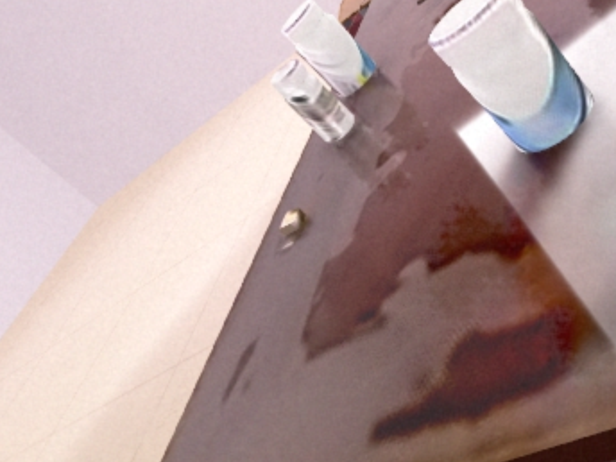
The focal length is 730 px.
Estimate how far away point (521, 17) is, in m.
0.323
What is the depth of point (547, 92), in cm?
33.2
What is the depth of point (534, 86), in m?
0.329
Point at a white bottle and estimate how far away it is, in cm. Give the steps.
Position in the image: (527, 92)
Edges: (459, 2), (567, 136)
Span in the image = √((567 − 459)² + (136 − 2)²) = 172 px
Real span ≈ 8.1 cm
Distance from the camera = focal length × real span ÷ span in the image = 730 × 8.1 ÷ 172 = 34.4 cm
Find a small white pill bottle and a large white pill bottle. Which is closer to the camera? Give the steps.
Small white pill bottle: at (330, 113), depth ≈ 55.8 cm
Large white pill bottle: at (339, 67), depth ≈ 62.5 cm
Compare the depths: 55.8 < 62.5
Answer: small white pill bottle
